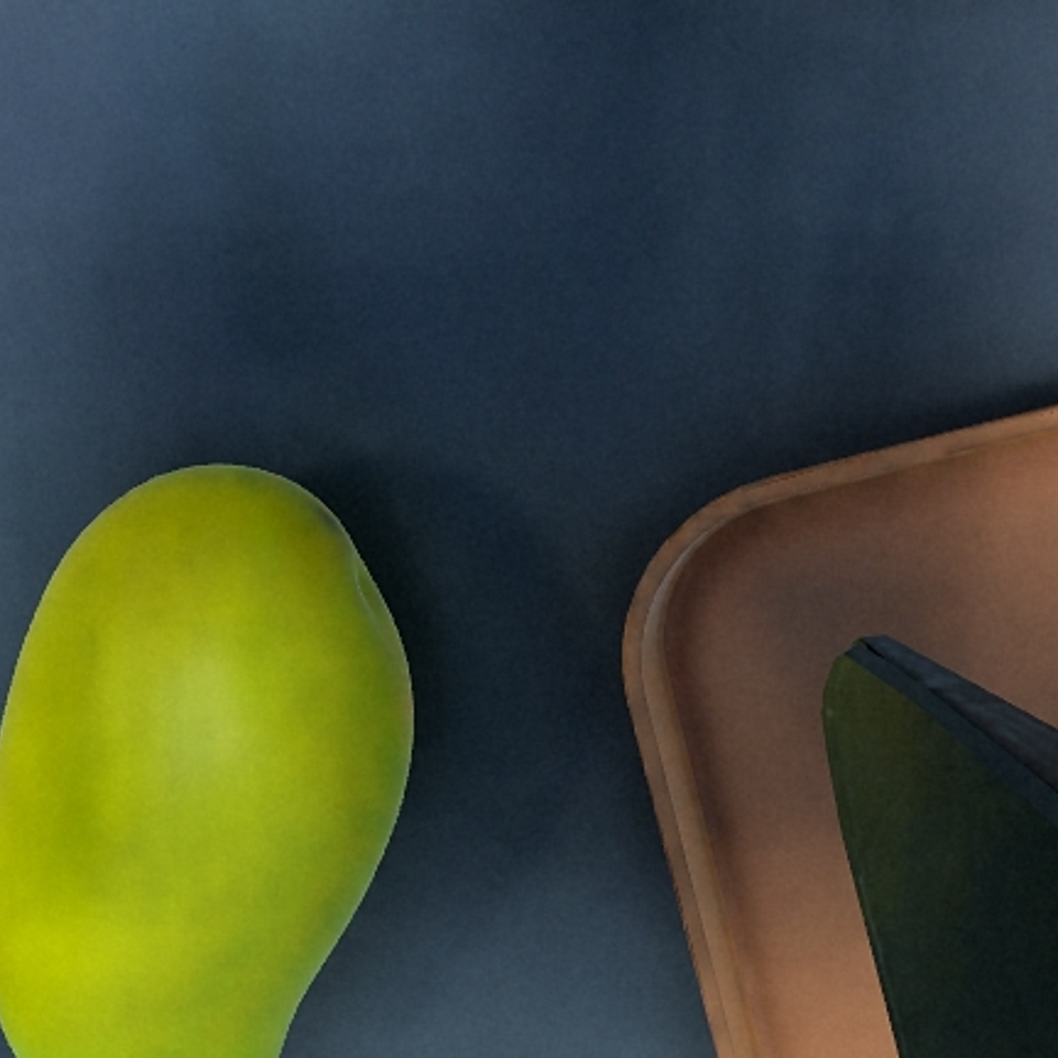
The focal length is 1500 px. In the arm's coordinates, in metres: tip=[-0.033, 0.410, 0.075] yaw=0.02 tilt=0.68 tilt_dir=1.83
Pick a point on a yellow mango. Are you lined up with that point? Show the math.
Yellow mango: pixel (189, 880)
Going straight down, the gripper lands at: (513, 431)
Error right in the image ≈ -0.040 m
Error up in the image ≈ -0.054 m
Image right, in the arm's axes = (cos(yaw), sin(yaw)) = (cos(0.02), sin(0.02)) = (1.000, 0.020)
Image up, in the arm's axes = (-sin(yaw), cos(yaw)) = (-0.020, 1.000)
Move = error right × image right + error up × image up = -0.040 × (1.000, 0.020) + (-0.054) × (-0.020, 1.000) = (-0.039, -0.055) m
Goal = tip + move = (-0.033, 0.410) + (-0.039, -0.055) = (-0.072, 0.355) m
Length of the move = √((-0.039)² + (-0.055)²) = 0.067 m
Lined up (within 0.02 m)? 0.067 ≥ 0.02, so no
